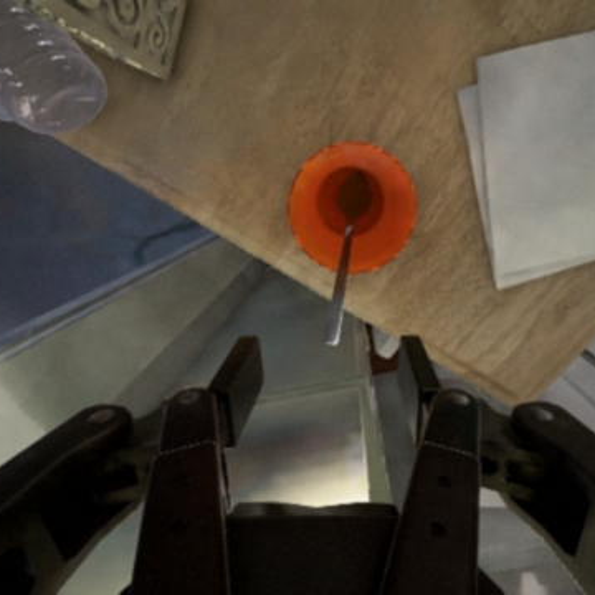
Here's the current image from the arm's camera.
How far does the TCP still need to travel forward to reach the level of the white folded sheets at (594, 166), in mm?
around 169 millimeters
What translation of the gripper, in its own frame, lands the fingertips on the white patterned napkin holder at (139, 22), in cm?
left by 11.7 centimeters; up by 15.5 centimeters; forward by 12.4 centimeters
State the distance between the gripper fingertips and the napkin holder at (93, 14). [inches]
around 8.4 inches
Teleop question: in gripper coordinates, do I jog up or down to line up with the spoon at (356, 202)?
up
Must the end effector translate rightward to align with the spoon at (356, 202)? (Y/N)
Y
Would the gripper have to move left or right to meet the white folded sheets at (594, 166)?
right
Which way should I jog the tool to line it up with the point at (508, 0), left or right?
right
